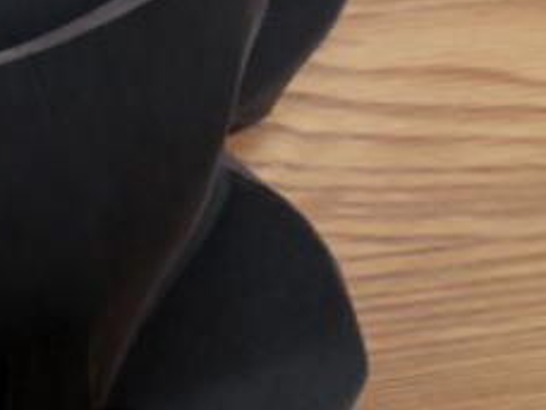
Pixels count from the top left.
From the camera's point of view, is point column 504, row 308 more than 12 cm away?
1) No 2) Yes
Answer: 2
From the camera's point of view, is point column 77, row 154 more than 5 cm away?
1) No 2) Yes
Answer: 2
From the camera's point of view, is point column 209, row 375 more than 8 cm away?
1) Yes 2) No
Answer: 1
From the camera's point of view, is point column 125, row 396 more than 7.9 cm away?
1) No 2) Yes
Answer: 2
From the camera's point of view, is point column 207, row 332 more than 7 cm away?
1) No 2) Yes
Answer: 2
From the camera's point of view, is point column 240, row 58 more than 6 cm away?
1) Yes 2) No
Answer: 1
